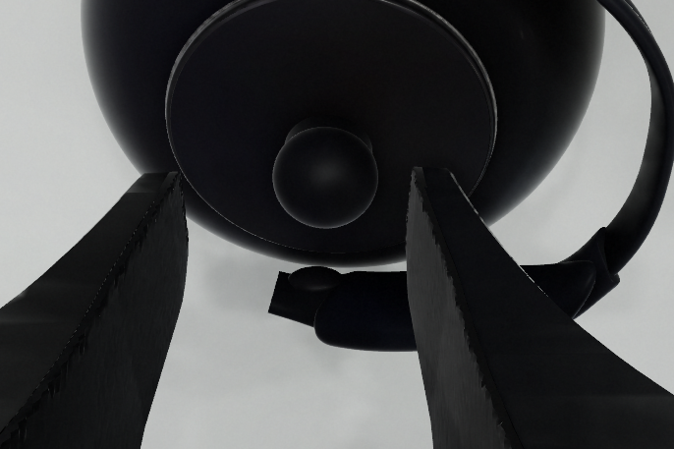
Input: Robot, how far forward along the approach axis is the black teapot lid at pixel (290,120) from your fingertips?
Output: 1.0 in
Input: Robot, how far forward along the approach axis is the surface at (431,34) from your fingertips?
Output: 1.1 in
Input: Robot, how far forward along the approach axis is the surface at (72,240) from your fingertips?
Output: 5.3 in
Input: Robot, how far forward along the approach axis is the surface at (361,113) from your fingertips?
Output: 1.0 in
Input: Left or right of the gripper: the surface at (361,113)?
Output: right
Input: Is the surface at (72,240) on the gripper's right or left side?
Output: left
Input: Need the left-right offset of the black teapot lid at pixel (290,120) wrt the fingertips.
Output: 0.1 in to the left
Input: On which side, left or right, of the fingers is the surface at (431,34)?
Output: right
